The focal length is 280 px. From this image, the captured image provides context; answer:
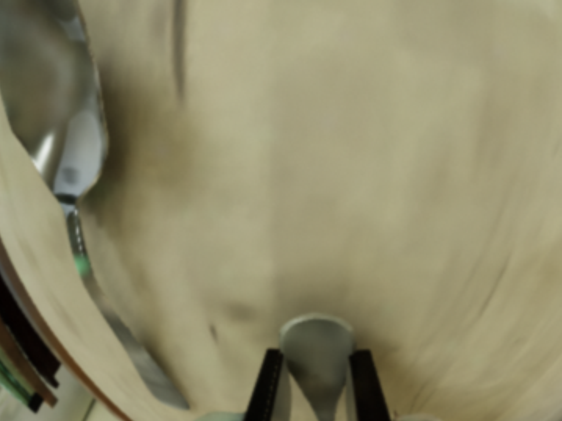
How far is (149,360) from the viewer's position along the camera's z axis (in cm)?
9.8

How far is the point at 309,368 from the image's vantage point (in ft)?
0.238

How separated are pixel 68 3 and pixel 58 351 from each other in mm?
340

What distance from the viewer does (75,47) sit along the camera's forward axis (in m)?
0.045

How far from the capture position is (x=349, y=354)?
0.224 feet

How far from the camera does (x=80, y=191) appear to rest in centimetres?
5.9

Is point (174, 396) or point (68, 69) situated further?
point (174, 396)

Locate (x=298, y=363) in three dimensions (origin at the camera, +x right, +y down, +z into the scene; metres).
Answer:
(0.004, 0.043, 0.072)

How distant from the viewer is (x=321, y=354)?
0.227ft

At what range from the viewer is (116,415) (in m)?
0.291

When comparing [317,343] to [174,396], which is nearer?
[317,343]

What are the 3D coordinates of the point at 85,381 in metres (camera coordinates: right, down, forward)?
(-0.251, 0.212, 0.249)

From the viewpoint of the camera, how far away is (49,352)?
364 mm

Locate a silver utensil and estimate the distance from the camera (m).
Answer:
[320,356], 0.070 m

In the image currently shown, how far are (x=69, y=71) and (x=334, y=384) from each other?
11.4 centimetres

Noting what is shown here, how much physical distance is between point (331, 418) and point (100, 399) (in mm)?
361

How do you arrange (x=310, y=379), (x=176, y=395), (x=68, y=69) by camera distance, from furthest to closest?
(x=176, y=395)
(x=310, y=379)
(x=68, y=69)
